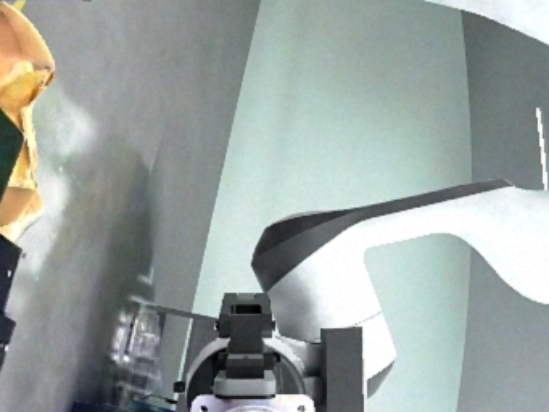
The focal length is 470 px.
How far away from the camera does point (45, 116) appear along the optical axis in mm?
1812

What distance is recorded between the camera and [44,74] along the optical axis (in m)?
0.95

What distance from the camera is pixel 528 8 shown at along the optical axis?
36.0cm

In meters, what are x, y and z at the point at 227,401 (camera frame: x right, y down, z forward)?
(-0.016, 0.071, 0.161)

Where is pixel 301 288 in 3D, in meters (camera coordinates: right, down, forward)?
(0.023, 0.070, 0.393)

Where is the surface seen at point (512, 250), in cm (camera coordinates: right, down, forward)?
(20.9, 4.3, 37.9)

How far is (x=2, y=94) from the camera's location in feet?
2.99

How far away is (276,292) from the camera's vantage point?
0.41m

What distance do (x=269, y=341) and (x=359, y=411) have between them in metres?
0.08

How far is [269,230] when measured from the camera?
424 millimetres

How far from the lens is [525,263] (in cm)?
37.4

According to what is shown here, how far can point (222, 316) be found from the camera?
21.0cm

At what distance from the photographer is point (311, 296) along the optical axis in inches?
15.37
